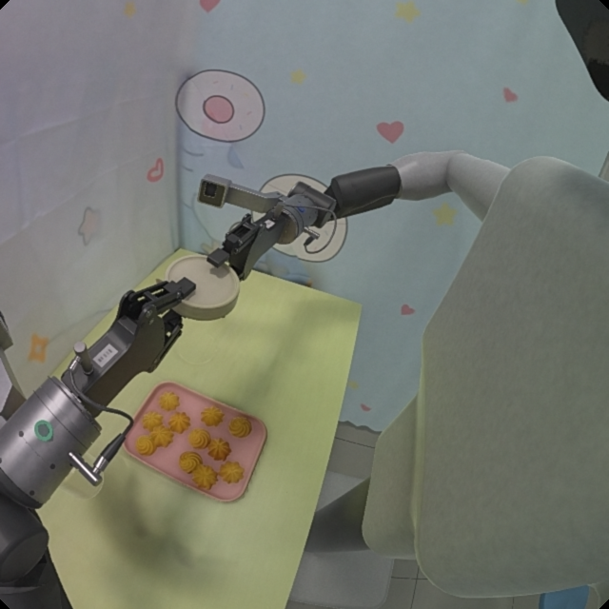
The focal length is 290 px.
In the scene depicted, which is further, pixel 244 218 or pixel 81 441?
pixel 244 218

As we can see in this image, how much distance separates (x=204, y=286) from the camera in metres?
0.27

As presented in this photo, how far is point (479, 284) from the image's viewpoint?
172 mm

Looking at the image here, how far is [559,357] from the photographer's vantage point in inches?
3.24

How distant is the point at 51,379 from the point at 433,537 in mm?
251

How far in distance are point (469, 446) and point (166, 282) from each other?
0.25 metres

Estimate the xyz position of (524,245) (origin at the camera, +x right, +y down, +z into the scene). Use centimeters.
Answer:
(12.0, -3.2, 12.5)

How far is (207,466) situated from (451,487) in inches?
16.31

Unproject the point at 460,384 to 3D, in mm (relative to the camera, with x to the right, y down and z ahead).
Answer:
(96, 50, 159)

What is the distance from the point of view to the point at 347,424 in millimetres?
1318

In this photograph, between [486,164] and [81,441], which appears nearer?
[81,441]

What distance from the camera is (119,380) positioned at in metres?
0.19

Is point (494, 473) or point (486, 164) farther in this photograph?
point (486, 164)

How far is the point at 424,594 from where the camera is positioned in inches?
27.55

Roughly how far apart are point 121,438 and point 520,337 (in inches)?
9.46

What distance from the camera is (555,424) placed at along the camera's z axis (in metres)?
0.07

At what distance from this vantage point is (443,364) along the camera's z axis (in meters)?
0.19
